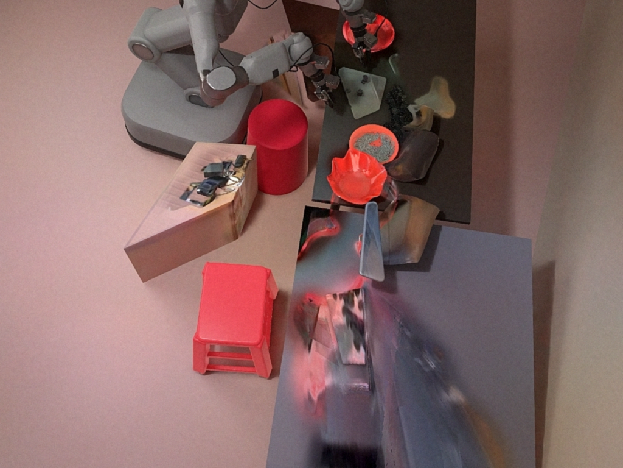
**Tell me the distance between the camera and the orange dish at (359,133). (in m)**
2.46 meters.

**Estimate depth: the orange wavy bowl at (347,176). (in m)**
2.39 meters.

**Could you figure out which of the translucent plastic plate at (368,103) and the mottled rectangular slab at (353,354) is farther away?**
The translucent plastic plate.

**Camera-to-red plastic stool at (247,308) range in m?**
2.36 meters.

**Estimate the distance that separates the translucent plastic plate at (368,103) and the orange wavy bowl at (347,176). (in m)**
0.36 meters.

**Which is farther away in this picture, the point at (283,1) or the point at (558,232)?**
The point at (283,1).

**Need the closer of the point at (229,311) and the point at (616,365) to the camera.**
The point at (616,365).

